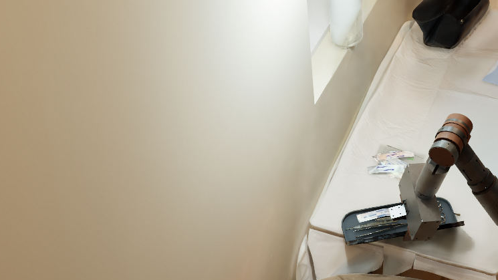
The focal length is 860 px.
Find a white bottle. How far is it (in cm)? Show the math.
Position in the image: (345, 10)
Endpoints: (330, 23), (362, 22)
Size in pixels = √((362 - 330)² + (23 - 22)²) = 32 px
True size ≈ 7.7 cm
Depth = focal length · true size / size in pixels = 860 · 7.7 / 32 = 206.9 cm
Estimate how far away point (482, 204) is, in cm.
176.1
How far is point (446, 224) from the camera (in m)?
1.920
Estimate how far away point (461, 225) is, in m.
1.928
